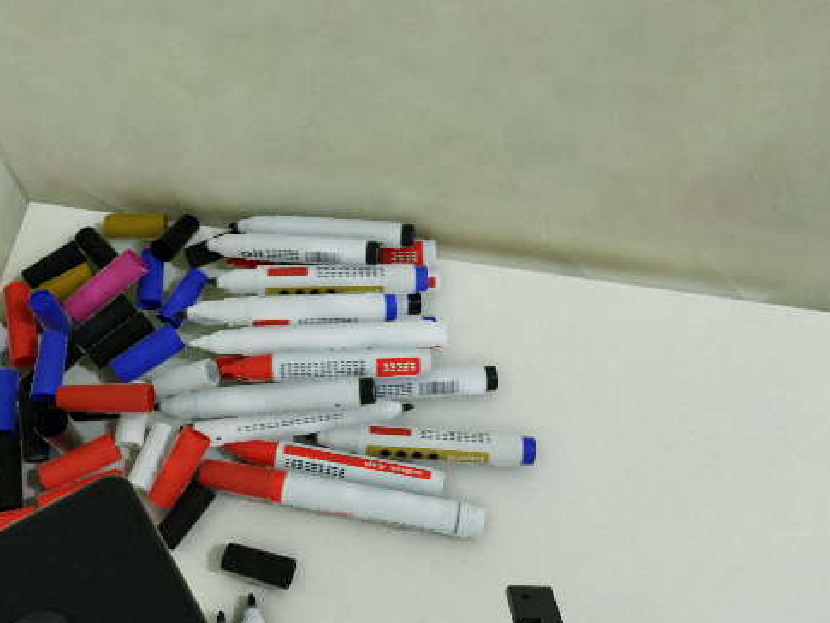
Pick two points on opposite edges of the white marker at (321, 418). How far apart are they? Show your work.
Actual span ≈ 12.0 cm
Endpoints: (203, 434), (414, 406)
Apparent span = √((414 - 203)² + (434 - 406)²) = 213 px
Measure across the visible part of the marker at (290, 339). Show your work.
Actual span ≈ 14.8 cm
Endpoints: (188, 343), (446, 333)
Apparent span = √((446 - 188)² + (343 - 333)²) = 258 px
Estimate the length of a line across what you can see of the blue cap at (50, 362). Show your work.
Actual span ≈ 4.0 cm
Endpoints: (43, 402), (57, 330)
Apparent span = √((57 - 43)² + (402 - 330)²) = 73 px
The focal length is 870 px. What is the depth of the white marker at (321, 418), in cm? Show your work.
Depth = focal length × actual span / apparent span = 870 × 12.0 / 213 = 49.0 cm
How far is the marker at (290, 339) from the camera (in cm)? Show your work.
Depth = focal length × actual span / apparent span = 870 × 14.8 / 258 = 49.9 cm
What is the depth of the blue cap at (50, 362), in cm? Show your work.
Depth = focal length × actual span / apparent span = 870 × 4.0 / 73 = 47.7 cm
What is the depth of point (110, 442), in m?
0.48
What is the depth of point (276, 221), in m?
0.53
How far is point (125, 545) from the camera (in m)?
0.13
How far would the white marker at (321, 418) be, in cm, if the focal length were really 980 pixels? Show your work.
Depth = focal length × actual span / apparent span = 980 × 12.0 / 213 = 55.2 cm
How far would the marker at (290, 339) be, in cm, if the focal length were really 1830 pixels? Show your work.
Depth = focal length × actual span / apparent span = 1830 × 14.8 / 258 = 105.0 cm
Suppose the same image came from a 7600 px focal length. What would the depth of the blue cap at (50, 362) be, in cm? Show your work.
Depth = focal length × actual span / apparent span = 7600 × 4.0 / 73 = 416.4 cm
